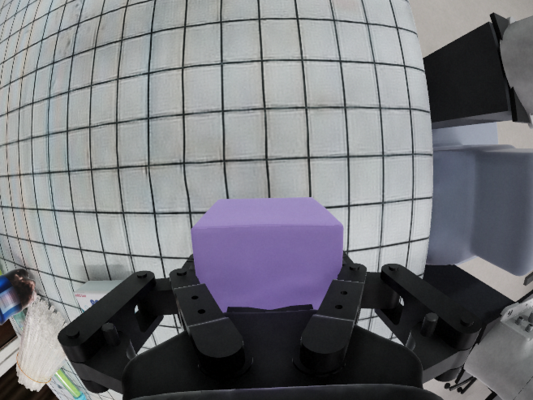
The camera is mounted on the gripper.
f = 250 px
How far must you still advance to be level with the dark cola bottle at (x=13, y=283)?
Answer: Estimated 0.028 meters.
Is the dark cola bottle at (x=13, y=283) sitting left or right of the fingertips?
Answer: Confirmed: left.
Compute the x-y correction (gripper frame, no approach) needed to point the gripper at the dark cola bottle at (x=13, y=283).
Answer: You'd move 0.340 meters to the left and 0.099 meters down.
